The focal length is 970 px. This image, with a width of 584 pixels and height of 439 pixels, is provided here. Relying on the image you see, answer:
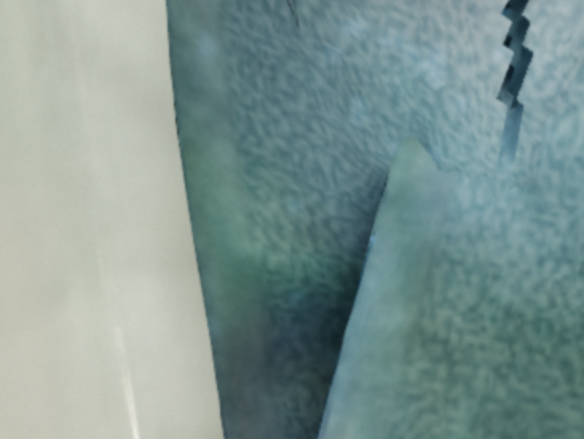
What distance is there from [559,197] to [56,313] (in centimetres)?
10.7

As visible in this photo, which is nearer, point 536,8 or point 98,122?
point 536,8

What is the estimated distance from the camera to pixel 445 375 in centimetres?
13.9

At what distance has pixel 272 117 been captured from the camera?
136mm

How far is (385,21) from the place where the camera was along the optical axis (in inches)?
5.07

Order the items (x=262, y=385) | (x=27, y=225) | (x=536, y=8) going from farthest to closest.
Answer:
1. (x=27, y=225)
2. (x=262, y=385)
3. (x=536, y=8)

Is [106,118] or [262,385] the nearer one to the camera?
[262,385]

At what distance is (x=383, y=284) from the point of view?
139 millimetres

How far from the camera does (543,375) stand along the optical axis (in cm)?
13.9

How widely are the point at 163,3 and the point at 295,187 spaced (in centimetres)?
7.4

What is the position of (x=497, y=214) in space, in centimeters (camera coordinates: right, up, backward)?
(3.0, 0.1, -14.1)

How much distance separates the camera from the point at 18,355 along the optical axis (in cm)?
19.4

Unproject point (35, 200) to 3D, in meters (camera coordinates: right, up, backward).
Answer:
(-0.050, 0.004, -0.197)

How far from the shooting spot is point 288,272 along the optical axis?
146 mm

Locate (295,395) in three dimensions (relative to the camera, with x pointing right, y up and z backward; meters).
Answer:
(0.001, -0.027, -0.153)

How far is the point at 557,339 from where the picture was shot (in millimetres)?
140

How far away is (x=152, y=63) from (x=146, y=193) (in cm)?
2.7

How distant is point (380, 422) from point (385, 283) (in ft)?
0.07

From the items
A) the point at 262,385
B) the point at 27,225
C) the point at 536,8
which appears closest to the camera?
the point at 536,8

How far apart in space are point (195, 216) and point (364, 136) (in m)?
0.03

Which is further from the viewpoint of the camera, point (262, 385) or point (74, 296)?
point (74, 296)

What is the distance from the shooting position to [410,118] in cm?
13.5

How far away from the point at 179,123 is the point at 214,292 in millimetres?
27
